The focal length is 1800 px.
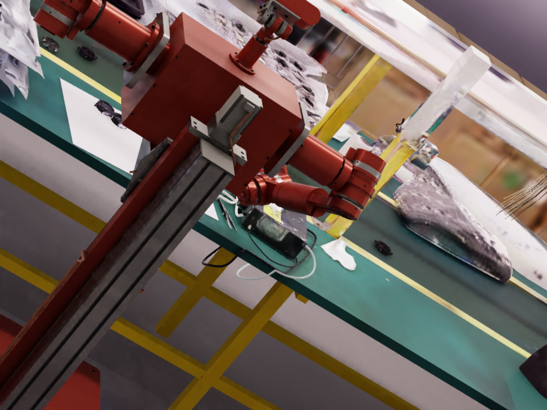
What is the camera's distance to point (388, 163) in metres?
4.609

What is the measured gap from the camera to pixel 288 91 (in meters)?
3.865

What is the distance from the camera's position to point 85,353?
3776 millimetres

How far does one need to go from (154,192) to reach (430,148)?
111.4cm

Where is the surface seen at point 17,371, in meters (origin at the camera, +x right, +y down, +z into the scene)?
(-0.545, 0.355, 3.847)

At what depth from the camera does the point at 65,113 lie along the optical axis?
165.76 inches

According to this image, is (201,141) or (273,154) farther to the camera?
(273,154)

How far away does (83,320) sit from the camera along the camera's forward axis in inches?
147.12

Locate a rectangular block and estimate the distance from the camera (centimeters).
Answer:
(455, 86), 450.9 centimeters

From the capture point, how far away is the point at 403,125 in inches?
181.11

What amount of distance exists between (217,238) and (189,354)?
120.5 cm

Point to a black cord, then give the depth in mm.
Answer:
(204, 264), 4363 mm

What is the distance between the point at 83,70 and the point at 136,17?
0.488 m

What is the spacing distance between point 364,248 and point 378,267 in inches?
3.43

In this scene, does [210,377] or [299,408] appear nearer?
[210,377]

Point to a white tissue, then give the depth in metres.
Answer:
(335,245), 4.646 metres

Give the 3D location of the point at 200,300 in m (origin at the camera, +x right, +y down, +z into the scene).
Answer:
(-0.233, 0.303, 5.727)

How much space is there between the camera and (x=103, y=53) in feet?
15.381

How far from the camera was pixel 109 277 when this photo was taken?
3692 millimetres

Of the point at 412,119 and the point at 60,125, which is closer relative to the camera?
the point at 60,125
